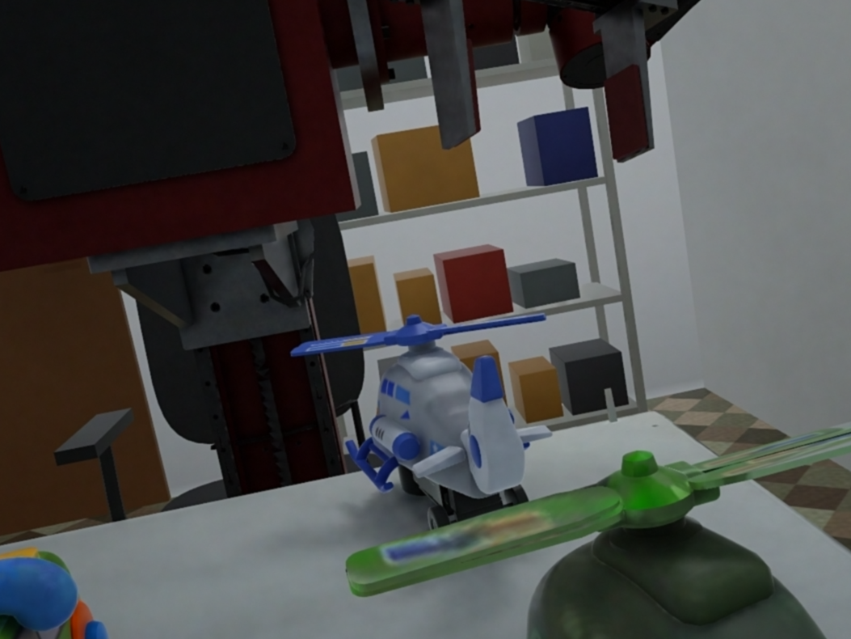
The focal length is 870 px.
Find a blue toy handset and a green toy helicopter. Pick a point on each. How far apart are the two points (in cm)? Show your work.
Blue toy handset: pixel (35, 604), depth ≈ 31.8 cm
Green toy helicopter: pixel (665, 619), depth ≈ 20.8 cm
Offset in the image plane ≈ 20.9 cm
Depth offset = 31.8 − 20.8 = 11.0 cm
Total distance = √(offset in the image plane² + depth offset²) = √(20.9² + 11.0²) = 23.6 cm
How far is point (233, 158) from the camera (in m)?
0.71
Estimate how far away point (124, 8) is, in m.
0.68
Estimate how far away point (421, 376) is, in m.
0.50
